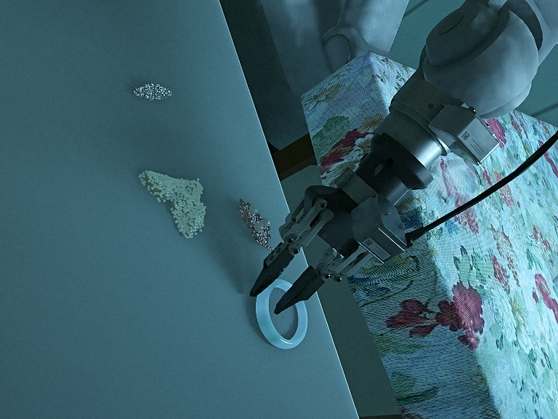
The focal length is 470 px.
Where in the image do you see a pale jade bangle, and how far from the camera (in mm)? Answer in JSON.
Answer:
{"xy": [266, 330], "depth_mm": 456}

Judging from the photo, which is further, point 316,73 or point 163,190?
point 316,73

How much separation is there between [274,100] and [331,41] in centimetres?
25.7

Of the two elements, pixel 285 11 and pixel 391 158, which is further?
pixel 285 11

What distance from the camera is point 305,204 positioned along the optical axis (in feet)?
1.458

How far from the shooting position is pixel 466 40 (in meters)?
0.394

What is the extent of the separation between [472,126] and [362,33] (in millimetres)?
978

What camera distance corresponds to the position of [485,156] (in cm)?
37.1

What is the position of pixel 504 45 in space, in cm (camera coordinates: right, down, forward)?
(18.6, -13.5, 38.7)

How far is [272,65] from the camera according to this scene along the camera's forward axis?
1.189 metres

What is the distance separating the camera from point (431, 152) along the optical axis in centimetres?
42.2

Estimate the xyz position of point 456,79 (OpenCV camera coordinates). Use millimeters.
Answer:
(153, -112, 406)

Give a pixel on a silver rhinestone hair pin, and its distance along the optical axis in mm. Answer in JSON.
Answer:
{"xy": [149, 89], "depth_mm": 460}

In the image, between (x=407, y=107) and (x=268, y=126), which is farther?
(x=268, y=126)

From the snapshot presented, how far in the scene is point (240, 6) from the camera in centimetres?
124.8

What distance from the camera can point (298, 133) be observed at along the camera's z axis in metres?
1.226

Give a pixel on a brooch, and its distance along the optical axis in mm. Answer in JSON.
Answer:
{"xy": [261, 232], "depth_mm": 501}

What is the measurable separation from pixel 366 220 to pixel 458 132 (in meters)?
0.098

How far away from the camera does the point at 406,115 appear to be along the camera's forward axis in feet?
1.378

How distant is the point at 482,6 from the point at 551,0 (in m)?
0.072
